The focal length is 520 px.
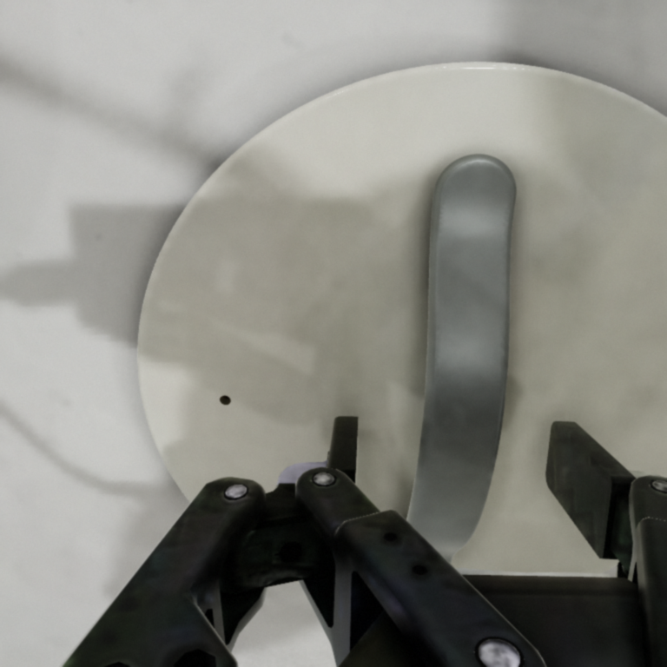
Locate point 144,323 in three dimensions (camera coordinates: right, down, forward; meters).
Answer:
(-0.059, -0.003, 0.164)

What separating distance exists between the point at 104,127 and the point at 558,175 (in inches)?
5.05

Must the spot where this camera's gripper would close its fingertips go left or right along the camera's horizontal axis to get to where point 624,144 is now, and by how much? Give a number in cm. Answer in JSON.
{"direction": "right", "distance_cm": 3.8}

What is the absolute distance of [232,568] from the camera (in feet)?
0.359

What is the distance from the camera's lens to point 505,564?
201 millimetres

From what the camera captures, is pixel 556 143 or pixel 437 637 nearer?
pixel 437 637

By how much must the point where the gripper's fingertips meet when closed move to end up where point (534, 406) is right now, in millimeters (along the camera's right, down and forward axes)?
(28, -10, 3)

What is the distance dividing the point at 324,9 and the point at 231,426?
129 mm

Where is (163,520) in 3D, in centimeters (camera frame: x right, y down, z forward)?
(-7.1, 7.9, 21.9)

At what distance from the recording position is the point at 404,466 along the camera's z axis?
18.3 cm

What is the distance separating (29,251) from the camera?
16.9 centimetres

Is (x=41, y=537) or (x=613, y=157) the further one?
(x=41, y=537)

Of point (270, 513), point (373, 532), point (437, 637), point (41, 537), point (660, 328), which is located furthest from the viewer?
point (41, 537)

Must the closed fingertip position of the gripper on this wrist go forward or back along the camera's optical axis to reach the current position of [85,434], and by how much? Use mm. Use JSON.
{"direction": "forward", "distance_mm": 34}

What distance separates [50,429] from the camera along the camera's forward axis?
0.654 ft

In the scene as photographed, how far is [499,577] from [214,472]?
0.122 metres

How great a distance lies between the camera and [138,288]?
0.174 meters

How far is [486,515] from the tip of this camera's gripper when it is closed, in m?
0.045

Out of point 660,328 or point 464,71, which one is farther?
point 660,328

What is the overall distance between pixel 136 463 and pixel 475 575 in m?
0.154

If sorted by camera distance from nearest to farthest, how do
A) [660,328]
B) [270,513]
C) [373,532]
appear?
[373,532]
[270,513]
[660,328]

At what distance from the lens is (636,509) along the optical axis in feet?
0.352

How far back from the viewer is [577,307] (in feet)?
0.505

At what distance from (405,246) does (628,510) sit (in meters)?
0.085

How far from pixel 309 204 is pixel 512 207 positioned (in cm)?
5.5

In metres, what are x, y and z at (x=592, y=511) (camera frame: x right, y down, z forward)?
(0.066, 0.045, 0.132)

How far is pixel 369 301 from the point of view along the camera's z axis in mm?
156
